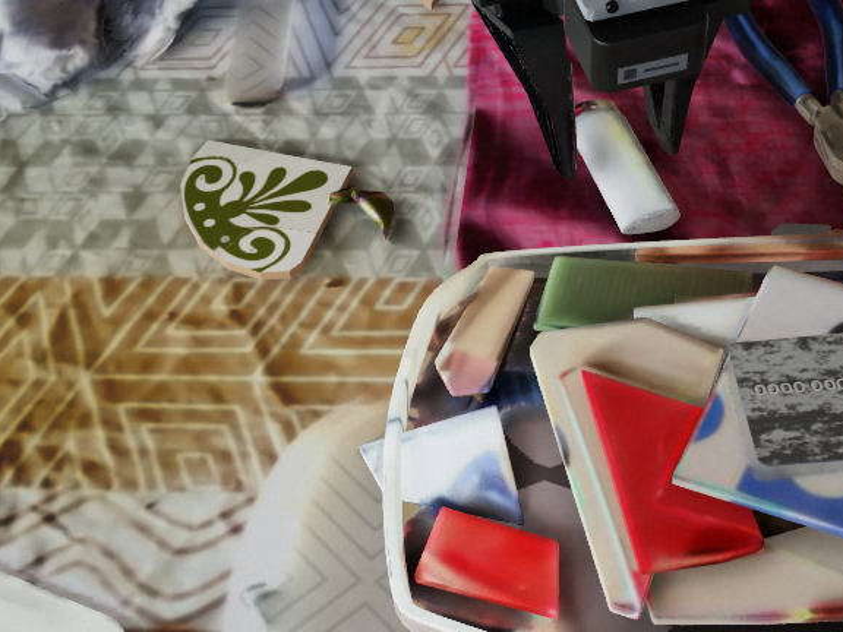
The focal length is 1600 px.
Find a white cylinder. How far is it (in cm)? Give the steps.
Position in the image: (624, 183)
Edges: (594, 181), (645, 153)
Size in pixels = sqrt((645 - 594)**2 + (181 - 153)**2) = 58 px
True size ~ 2.5 cm
Distance = focal length * true size / size in pixels = 1600 * 2.5 / 58 = 69.0 cm
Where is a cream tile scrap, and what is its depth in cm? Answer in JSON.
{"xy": [695, 367], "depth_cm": 52.5}
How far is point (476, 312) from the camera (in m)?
0.56
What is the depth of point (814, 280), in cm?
53.9
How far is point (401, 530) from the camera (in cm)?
51.1
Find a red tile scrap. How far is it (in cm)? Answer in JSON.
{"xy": [653, 448], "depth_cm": 50.0}
